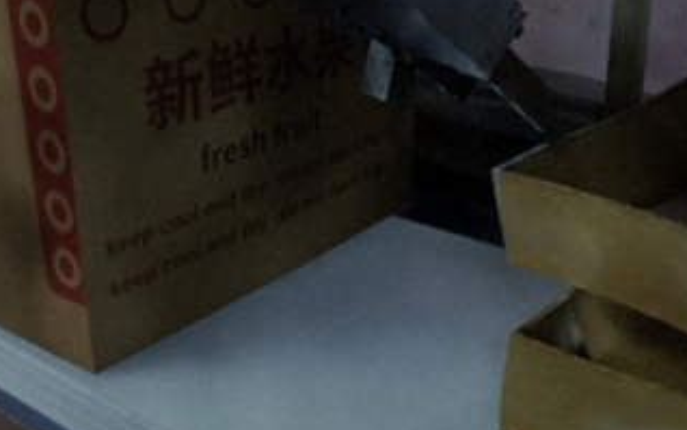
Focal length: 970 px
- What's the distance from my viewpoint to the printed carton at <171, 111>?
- It's 74.3 cm away.
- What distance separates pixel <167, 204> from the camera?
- 76.5 cm from the camera.
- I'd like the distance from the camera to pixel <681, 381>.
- I'd say 68.6 cm.
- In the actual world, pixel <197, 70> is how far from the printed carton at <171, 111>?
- I get 3.9 cm.
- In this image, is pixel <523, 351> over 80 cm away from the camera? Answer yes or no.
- No.
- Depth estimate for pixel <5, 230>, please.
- Roughly 77.1 cm from the viewpoint.
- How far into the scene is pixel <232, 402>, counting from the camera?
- The camera is 71.8 cm from pixel <232, 402>.
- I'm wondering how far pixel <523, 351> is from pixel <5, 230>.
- Looks like 42.0 cm.
